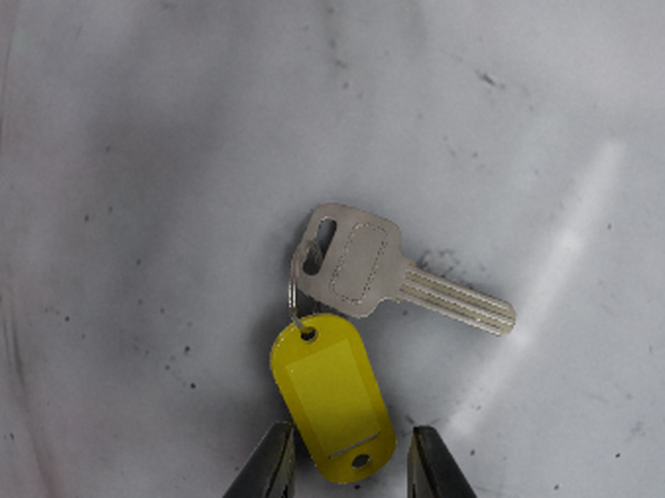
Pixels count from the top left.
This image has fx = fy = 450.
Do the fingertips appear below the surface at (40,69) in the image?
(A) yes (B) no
A

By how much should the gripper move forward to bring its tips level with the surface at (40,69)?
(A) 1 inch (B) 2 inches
B

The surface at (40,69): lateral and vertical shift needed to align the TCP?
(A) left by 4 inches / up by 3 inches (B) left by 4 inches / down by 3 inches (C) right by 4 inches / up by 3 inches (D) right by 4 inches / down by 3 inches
A

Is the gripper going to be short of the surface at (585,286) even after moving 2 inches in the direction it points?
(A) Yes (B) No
B

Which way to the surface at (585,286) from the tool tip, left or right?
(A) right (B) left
A

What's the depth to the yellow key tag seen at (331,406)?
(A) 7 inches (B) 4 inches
B

